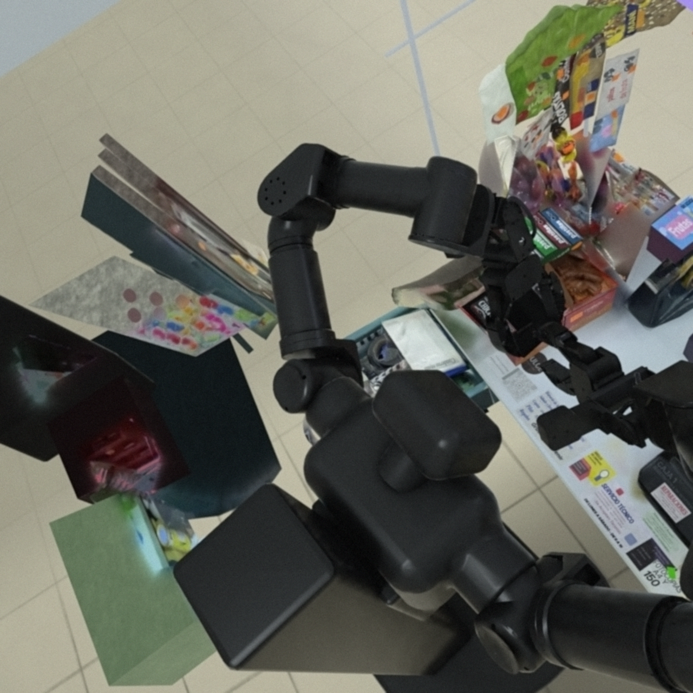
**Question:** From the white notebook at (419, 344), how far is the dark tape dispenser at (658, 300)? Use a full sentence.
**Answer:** A straight line from the white notebook at (419, 344) to the dark tape dispenser at (658, 300) would be 0.46 m long.

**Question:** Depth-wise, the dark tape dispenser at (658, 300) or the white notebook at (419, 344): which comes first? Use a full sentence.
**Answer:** Of the white notebook at (419, 344) and the dark tape dispenser at (658, 300), the one nearer the lens is the dark tape dispenser.

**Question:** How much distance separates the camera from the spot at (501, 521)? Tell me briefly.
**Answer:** The spot at (501, 521) sits 0.82 m from the camera.

